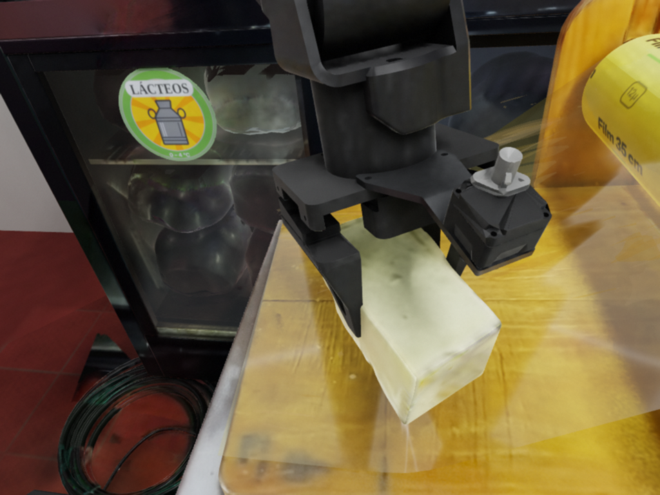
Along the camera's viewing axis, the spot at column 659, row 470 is three hundred ten millimetres out.
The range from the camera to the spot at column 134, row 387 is one thousand four hundred nineteen millimetres.
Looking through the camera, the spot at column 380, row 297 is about two hundred sixty-three millimetres away.
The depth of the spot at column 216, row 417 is three hundred ninety-eight millimetres.
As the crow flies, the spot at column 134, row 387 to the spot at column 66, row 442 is two hundred twelve millimetres.
